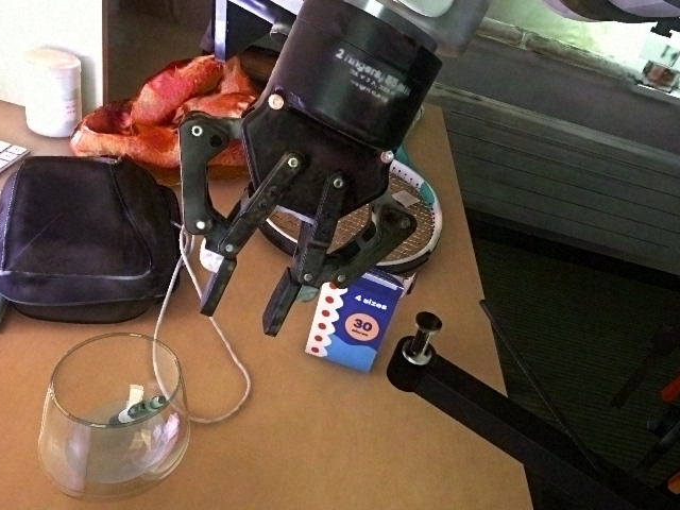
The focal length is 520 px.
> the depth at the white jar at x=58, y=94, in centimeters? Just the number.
66.8
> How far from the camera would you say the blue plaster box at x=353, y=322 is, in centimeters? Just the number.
49.4
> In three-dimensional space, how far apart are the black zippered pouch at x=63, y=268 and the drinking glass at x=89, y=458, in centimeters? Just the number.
21.0
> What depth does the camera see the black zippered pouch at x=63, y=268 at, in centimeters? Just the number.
47.3
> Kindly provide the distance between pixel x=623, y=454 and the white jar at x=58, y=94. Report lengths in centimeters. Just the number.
170.9
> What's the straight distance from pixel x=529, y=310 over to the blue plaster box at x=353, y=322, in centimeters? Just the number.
173.0
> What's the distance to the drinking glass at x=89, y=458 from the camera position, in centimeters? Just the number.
32.2
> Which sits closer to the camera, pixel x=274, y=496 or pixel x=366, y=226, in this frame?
pixel x=366, y=226
